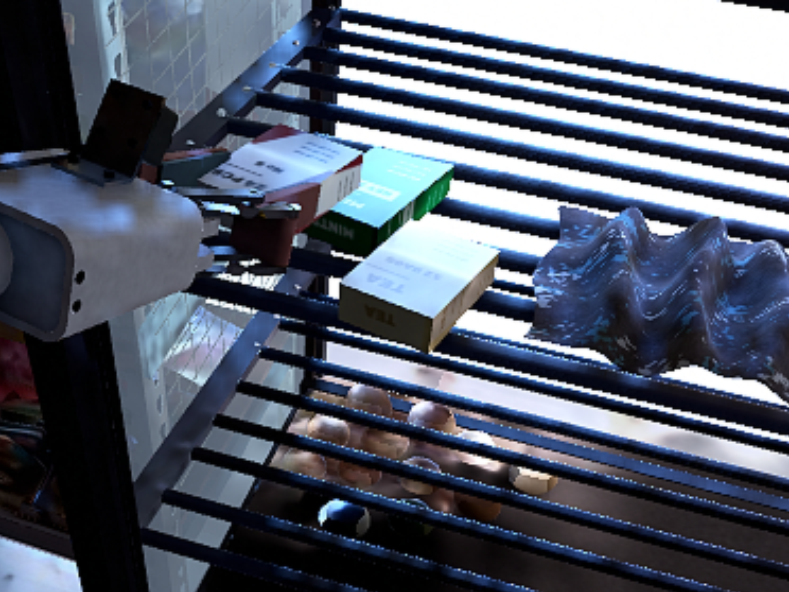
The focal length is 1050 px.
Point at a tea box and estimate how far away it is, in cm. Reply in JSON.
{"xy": [429, 302], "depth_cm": 53.6}
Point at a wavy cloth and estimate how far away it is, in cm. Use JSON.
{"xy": [720, 296], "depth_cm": 58.6}
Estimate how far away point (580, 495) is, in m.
1.147
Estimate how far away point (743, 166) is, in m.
0.755
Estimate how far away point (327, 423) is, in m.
1.154
